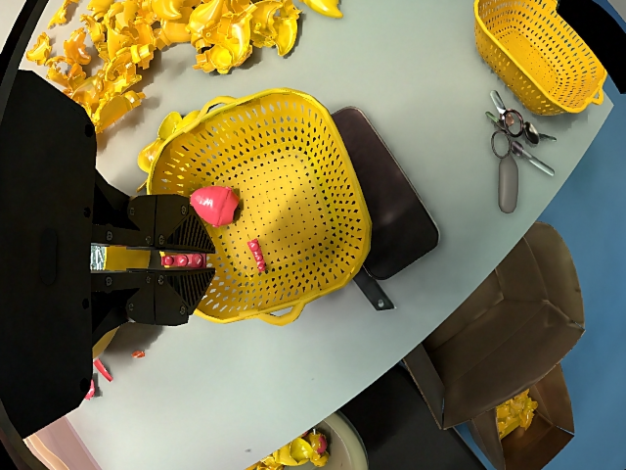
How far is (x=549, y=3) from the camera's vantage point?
0.835 ft

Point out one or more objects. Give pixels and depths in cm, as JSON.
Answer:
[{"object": "red shell", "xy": [214, 206], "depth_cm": 28.3}, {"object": "red strip", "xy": [192, 259], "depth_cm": 20.1}, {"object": "yellow mesh basket", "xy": [156, 170], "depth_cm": 25.2}]

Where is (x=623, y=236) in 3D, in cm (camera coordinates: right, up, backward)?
(147.4, -0.7, -99.9)

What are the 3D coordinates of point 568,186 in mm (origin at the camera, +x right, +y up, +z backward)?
(1072, 203, -1024)

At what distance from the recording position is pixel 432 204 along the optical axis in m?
0.31

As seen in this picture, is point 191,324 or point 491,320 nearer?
point 191,324

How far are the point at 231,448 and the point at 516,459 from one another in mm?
1046

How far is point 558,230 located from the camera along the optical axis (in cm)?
101.5

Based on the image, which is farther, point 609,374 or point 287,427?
point 609,374

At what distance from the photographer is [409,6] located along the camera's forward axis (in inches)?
12.68

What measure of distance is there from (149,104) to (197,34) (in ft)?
0.33

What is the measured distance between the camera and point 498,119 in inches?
11.76

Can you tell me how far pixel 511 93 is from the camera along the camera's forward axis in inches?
12.26

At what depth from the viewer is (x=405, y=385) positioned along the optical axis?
2.296ft

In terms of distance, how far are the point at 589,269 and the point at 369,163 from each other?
134.8cm

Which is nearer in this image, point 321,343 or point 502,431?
point 321,343

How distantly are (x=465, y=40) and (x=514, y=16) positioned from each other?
4.02 inches

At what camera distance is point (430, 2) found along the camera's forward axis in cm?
32.2
